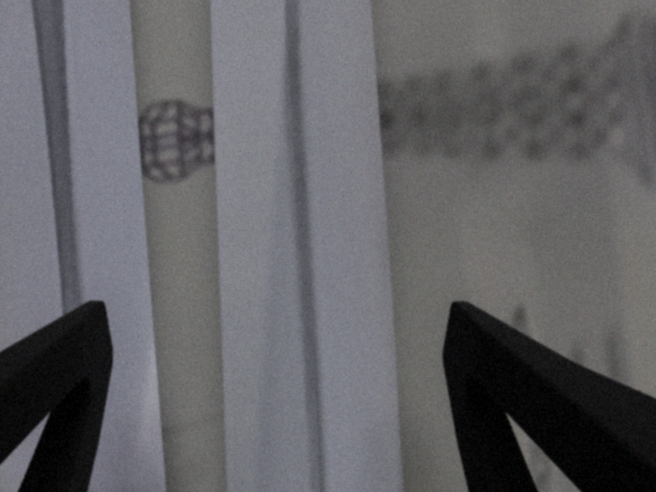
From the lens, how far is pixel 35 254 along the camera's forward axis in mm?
168

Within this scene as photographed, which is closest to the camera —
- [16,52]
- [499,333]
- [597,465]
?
[597,465]

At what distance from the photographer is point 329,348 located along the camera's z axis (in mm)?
176

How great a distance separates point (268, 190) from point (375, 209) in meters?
0.031

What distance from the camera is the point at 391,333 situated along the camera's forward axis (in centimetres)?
18.0

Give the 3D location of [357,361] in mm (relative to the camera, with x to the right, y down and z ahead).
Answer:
(8, 32, 177)

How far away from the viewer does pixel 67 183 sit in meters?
0.173

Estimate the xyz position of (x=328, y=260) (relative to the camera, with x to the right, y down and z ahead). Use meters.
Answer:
(0.000, 0.004, 0.177)

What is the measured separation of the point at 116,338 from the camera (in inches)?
6.72

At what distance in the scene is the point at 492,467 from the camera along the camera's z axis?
104 mm

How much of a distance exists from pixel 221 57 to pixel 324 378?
0.313 ft

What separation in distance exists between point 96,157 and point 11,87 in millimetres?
31

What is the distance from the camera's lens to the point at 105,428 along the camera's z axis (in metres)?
0.169

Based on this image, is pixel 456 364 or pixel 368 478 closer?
pixel 456 364

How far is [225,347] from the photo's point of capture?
17.5 cm

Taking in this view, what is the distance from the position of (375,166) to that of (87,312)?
99 millimetres

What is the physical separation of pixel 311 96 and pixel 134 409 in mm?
100

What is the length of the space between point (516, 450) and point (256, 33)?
12.8 centimetres

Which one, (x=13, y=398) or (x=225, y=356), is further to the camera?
(x=225, y=356)

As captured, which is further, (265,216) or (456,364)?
(265,216)

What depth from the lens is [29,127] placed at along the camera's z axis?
16.8cm

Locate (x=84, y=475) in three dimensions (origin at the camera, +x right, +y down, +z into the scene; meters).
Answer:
(-0.041, 0.039, 0.104)

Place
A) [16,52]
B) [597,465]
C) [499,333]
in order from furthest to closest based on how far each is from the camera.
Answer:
[16,52]
[499,333]
[597,465]
